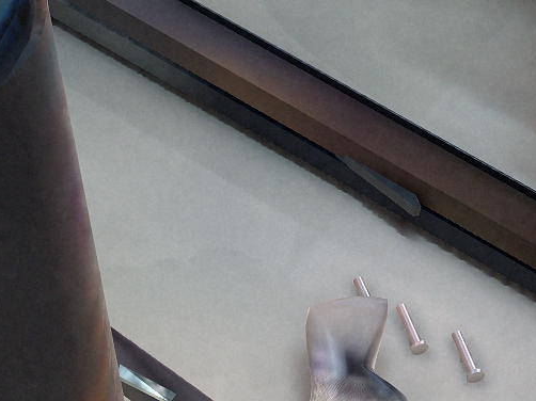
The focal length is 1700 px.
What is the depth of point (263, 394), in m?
0.898
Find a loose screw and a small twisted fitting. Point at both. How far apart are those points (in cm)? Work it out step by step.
Loose screw: pixel (472, 378), depth ≈ 90.7 cm
Small twisted fitting: pixel (331, 362), depth ≈ 85.2 cm
Gap across the image ≈ 7.9 cm
Depth gap = 90.7 − 85.2 = 5.5 cm
Straight-line distance = √(gap across the image² + depth gap²) = √(7.9² + 5.5²) = 9.6 cm
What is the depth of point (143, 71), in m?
1.025
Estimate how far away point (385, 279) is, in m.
0.947
